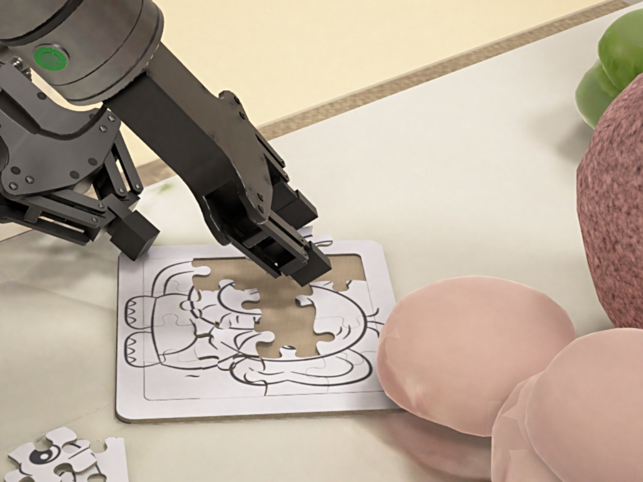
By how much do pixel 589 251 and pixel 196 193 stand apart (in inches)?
6.92

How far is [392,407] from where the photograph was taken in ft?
2.179

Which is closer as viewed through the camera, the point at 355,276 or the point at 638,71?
the point at 355,276

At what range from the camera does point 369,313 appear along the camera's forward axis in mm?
721

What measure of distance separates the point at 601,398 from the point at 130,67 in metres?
0.232

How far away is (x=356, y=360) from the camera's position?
2.266 ft

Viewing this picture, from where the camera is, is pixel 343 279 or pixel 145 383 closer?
pixel 145 383

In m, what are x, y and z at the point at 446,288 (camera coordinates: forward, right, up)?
(0.668, 0.056, -0.021)

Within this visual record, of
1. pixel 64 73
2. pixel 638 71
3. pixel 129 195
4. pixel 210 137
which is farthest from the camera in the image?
pixel 638 71

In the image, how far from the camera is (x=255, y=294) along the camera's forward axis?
73.1 centimetres

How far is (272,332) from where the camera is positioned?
0.703m

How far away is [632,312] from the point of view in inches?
25.05

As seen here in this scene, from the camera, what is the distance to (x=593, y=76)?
0.847 metres

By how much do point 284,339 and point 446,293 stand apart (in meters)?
0.088

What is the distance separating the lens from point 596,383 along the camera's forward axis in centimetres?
54.7

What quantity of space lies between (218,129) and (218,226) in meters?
0.044

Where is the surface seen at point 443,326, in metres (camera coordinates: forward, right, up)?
(0.642, 0.053, -0.037)

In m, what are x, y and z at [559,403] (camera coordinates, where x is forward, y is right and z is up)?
(0.550, 0.088, -0.060)

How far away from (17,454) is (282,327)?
0.146m

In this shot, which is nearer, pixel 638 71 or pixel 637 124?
pixel 637 124

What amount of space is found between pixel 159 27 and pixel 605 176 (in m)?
0.198

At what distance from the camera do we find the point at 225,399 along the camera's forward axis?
0.665 meters

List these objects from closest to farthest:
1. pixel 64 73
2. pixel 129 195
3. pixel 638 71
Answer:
pixel 64 73 < pixel 129 195 < pixel 638 71
